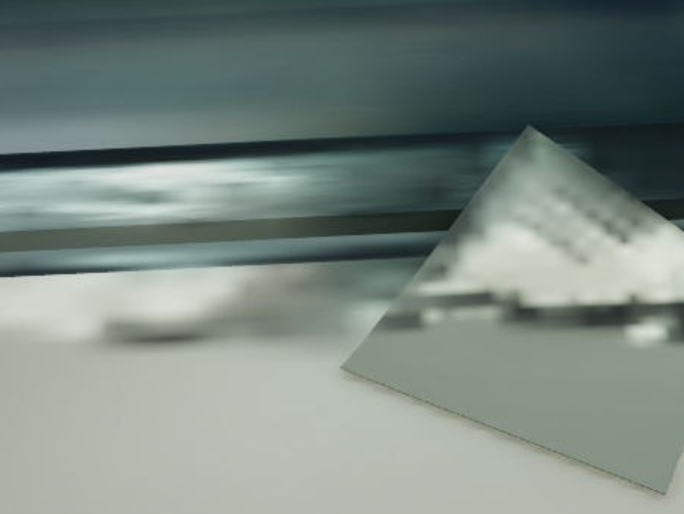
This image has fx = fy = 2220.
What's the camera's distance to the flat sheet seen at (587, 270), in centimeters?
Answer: It's about 84.1 cm away.
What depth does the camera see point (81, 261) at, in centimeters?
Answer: Its depth is about 88.3 cm.
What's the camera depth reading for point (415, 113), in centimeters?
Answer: Around 96.3 cm.
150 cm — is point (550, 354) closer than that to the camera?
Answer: yes
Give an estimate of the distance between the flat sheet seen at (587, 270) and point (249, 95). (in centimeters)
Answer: They're about 21.1 cm apart.
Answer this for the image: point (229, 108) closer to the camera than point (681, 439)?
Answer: no
